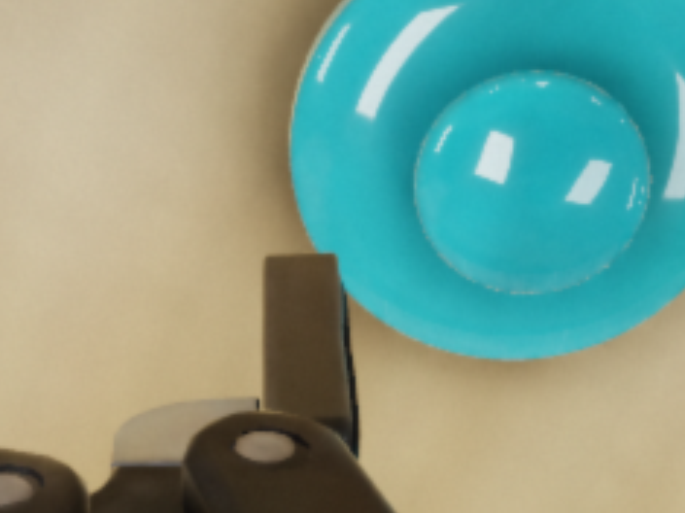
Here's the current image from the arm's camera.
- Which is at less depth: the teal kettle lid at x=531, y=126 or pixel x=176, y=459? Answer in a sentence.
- I'd say pixel x=176, y=459.
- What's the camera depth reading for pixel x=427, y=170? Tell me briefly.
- Looks like 203 millimetres.
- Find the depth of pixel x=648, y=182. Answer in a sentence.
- I'd say 204 millimetres.
